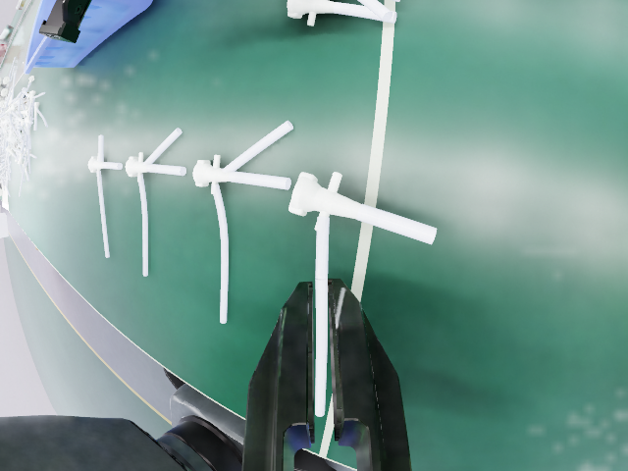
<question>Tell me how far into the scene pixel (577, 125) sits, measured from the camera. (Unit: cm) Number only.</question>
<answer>7.3</answer>
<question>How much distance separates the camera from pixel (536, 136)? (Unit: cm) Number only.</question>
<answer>8.1</answer>
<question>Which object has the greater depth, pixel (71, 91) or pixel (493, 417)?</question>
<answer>pixel (71, 91)</answer>
